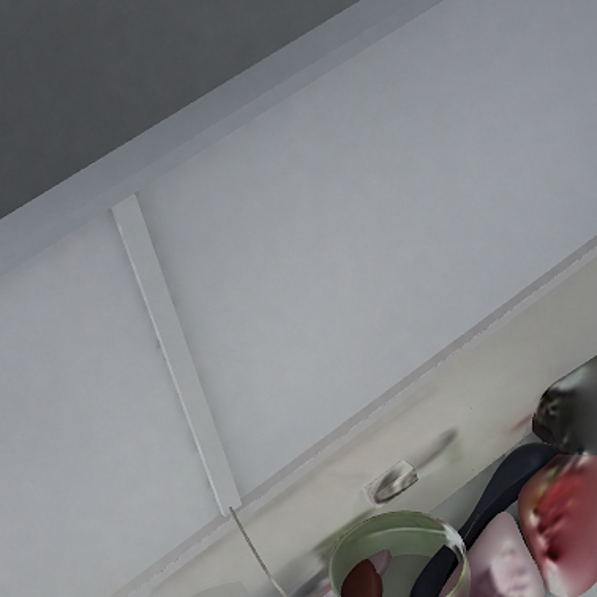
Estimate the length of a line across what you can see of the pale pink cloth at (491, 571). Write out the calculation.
True size ≈ 14.1 cm
Opposite edges: (470, 580), (532, 556)
Size in pixels = sqrt((532 - 470)^2 + (580 - 556)^2) = 66 px
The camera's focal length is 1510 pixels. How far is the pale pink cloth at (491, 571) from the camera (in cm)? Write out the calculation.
Depth = focal length * true size / size in pixels = 1510 * 14.1 / 66 = 322.6 cm
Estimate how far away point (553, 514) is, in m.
3.094
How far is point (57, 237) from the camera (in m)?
2.238
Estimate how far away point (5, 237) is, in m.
2.220
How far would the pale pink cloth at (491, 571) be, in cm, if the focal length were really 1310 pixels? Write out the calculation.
Depth = focal length * true size / size in pixels = 1310 * 14.1 / 66 = 279.9 cm
